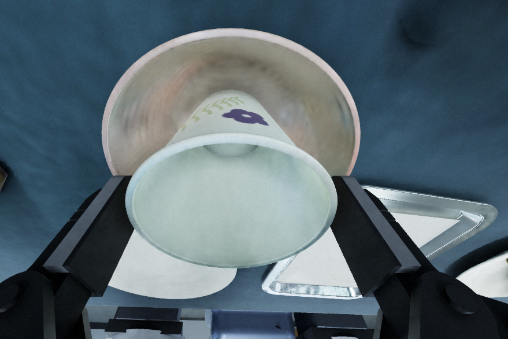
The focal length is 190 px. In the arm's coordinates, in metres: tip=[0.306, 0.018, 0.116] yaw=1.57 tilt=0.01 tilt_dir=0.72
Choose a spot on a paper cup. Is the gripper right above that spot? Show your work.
Paper cup: pixel (215, 173)
Spot straight below the gripper: (233, 128)
Offset right in the image ≈ -0.012 m
Offset up in the image ≈ -0.025 m
Image right, in the arm's axes = (cos(yaw), sin(yaw)) = (cos(1.57), sin(1.57)) = (0.001, 1.000)
Image up, in the arm's axes = (-sin(yaw), cos(yaw)) = (-1.000, 0.001)
Move = offset right × image right + offset up × image up = -0.012 × (0.001, 1.000) + (-0.025) × (-1.000, 0.001) = (0.025, -0.012) m
Target = tip + move = (0.306, 0.018) + (0.025, -0.012) = (0.331, 0.006) m
Length of the move = √(0.025² + (-0.012)²) = 0.028 m
Lined up (within 0.02 m)? 0.028 ≥ 0.02, so no
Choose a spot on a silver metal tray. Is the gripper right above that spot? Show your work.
Silver metal tray: pixel (401, 199)
Spot straight below the gripper: (233, 128)
Offset right in the image ≈ 0.156 m
Offset up in the image ≈ -0.074 m
Image right, in the arm's axes = (cos(yaw), sin(yaw)) = (cos(1.57), sin(1.57)) = (0.001, 1.000)
Image up, in the arm's axes = (-sin(yaw), cos(yaw)) = (-1.000, 0.001)
Move = offset right × image right + offset up × image up = 0.156 × (0.001, 1.000) + (-0.074) × (-1.000, 0.001) = (0.074, 0.156) m
Target = tip + move = (0.306, 0.018) + (0.074, 0.156) = (0.380, 0.174) m
Length of the move = √(0.074² + 0.156²) = 0.173 m
Lined up (within 0.02 m)? 0.173 ≥ 0.02, so no
